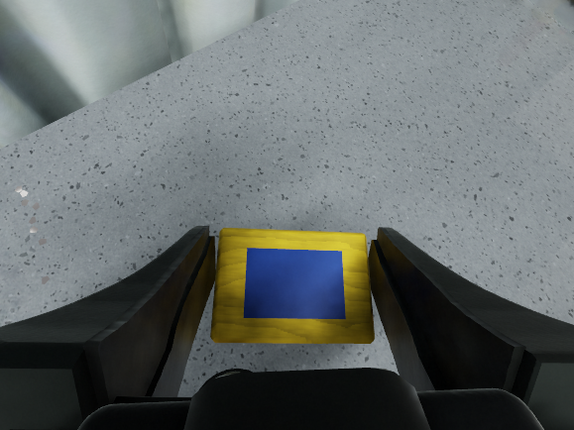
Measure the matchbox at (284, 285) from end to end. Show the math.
Real size ≈ 4.7 cm
Edge pixels: (215, 285), (370, 287)
Apparent size = √((370 − 215)² + (287 − 285)²) = 155 px
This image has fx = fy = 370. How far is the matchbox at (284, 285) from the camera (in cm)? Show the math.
Distance = focal length × real size / apparent size = 370 × 4.7 / 155 = 11.2 cm
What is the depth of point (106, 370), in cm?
5.2
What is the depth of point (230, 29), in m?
0.27
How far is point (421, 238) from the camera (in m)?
0.20
